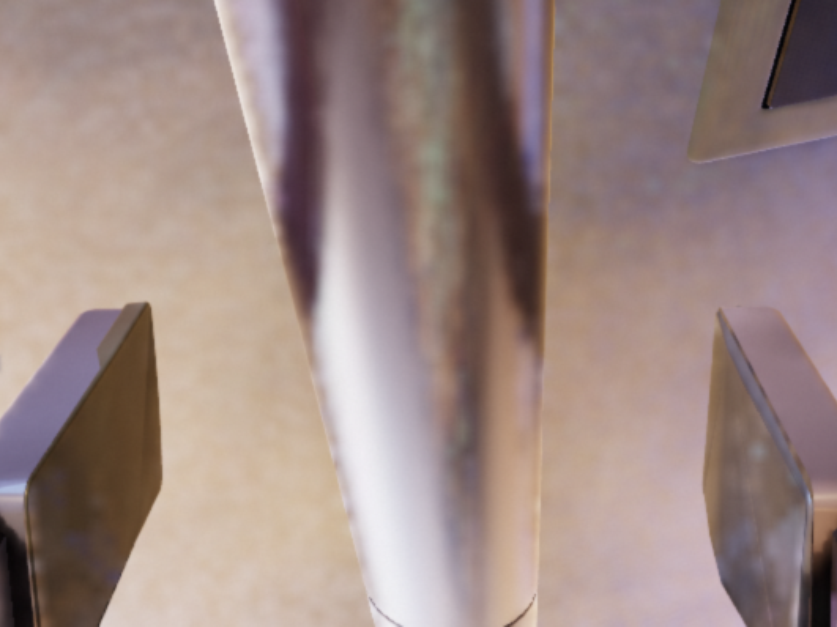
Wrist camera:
Where's the surface at (18, 2) relative to you, gripper frame, all three ways? 9.4 centimeters left, 1.3 centimeters up, 16.7 centimeters forward.
In order to align with the surface at (221, 41), should the arm translate left or right? Left.
What advance is still needed to bring the fingertips level with the surface at (221, 41)? 18.9 centimeters.
